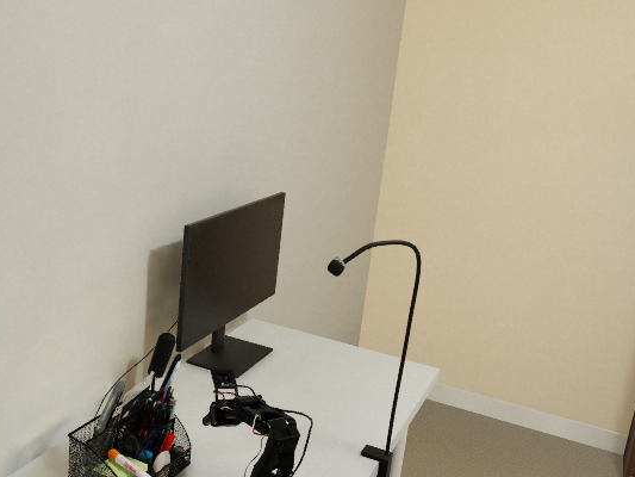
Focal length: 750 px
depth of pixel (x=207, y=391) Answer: 188 cm
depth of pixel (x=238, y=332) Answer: 227 cm
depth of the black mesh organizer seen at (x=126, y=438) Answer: 145 cm
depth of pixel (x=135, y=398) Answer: 150 cm
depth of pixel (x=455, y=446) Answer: 324 cm
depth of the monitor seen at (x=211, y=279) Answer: 189 cm
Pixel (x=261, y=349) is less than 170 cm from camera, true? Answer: Nope
